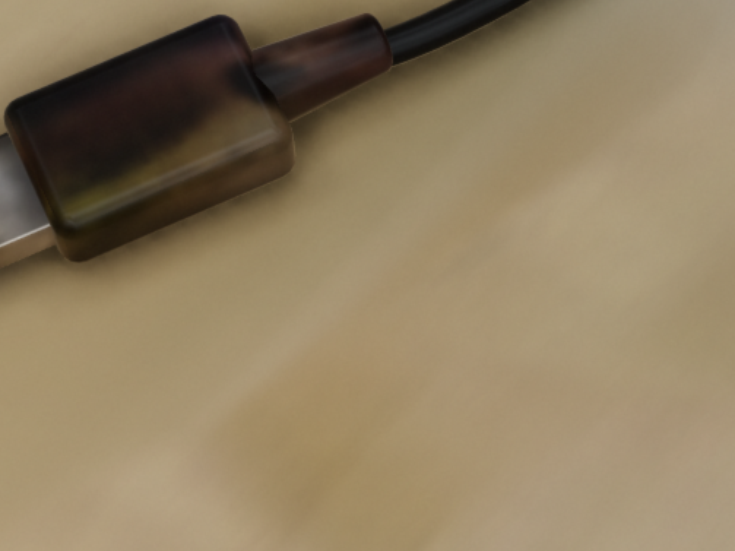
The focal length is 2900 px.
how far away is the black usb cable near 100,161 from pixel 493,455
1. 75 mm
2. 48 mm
2

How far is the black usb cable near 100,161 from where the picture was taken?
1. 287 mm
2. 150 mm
1

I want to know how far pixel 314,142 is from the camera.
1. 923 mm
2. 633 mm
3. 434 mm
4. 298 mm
4

